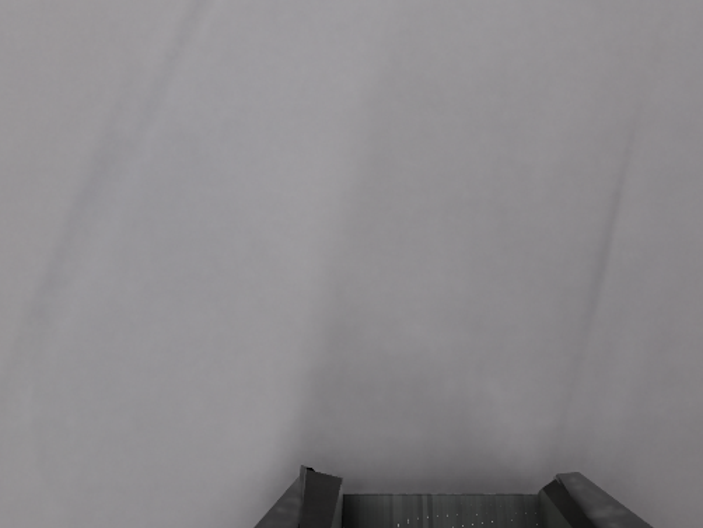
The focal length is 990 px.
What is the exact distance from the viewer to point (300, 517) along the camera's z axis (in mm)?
94

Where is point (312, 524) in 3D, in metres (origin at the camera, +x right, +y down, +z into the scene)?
(-0.003, 0.023, 0.090)

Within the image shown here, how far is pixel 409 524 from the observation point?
111 millimetres

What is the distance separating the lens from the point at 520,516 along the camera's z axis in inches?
4.40

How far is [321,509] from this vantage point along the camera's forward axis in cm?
9.3

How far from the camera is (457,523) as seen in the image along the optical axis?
11.1 cm

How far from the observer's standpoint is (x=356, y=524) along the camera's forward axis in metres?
0.112

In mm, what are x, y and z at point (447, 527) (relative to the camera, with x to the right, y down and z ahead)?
(11, 29, 111)

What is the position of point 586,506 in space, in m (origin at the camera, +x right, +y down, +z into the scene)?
(0.023, 0.023, 0.096)

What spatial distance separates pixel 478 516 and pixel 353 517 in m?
0.014

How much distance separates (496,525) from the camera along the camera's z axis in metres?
0.111

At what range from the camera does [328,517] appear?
9.0 cm

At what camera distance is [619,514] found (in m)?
0.093
